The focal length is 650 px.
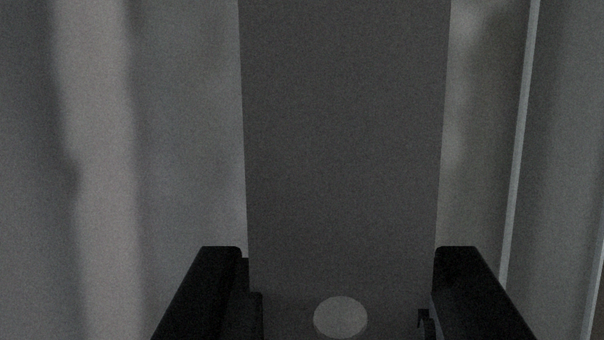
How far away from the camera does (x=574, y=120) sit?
0.121 metres

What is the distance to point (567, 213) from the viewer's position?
127mm

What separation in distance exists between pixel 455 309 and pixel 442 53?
0.023m

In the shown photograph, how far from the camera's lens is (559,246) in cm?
13.0

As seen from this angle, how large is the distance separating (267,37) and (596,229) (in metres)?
0.099

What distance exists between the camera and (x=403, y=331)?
0.208 ft

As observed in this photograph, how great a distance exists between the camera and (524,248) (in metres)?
0.130

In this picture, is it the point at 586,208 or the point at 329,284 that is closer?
the point at 329,284

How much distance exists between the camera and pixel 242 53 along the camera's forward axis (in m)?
0.055

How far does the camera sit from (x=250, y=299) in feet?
0.200

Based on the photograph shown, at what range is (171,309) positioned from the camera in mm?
58

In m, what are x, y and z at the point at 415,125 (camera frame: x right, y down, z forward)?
(0.010, -0.004, 0.057)

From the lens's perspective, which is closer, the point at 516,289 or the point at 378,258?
the point at 378,258

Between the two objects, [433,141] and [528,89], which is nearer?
[433,141]

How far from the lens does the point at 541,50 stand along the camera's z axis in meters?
0.117

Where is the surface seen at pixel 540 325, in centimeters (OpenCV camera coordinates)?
(5.0, 3.3, 13.6)

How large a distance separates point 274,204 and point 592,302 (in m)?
0.097

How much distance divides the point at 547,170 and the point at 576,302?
0.030 meters

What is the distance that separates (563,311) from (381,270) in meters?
0.089

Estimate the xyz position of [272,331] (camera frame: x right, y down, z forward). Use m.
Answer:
(-0.003, 0.016, 0.064)

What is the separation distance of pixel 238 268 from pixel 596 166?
0.281 ft
